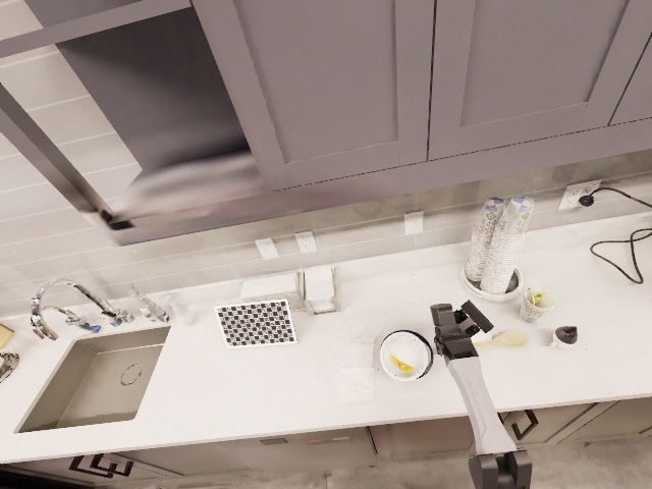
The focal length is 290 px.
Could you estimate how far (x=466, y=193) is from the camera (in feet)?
3.501

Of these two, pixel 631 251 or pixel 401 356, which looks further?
pixel 631 251

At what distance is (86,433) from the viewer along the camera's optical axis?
1068 mm

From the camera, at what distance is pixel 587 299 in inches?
41.90

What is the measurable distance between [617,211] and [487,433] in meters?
1.157

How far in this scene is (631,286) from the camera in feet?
3.495

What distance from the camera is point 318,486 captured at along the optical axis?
1497mm

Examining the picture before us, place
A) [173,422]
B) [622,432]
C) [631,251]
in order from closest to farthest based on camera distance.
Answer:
[173,422] → [631,251] → [622,432]

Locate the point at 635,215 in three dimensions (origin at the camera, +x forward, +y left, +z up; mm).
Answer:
(1166, -1254, 118)

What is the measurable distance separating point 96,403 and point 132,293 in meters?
0.588

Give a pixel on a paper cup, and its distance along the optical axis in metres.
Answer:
(528, 317), 1.017 metres

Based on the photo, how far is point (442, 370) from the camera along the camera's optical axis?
3.233 ft

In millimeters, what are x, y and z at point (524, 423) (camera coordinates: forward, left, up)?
(1109, -764, -690)

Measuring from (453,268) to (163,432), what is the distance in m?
1.298

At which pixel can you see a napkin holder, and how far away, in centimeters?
(337,307), 121.0 centimeters

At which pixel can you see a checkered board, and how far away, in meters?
[276,323], 1.140 meters

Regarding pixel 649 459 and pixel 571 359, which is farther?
pixel 649 459

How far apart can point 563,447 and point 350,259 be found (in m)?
1.424

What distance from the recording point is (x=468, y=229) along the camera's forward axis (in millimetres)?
1193

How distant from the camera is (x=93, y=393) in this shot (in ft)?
4.497
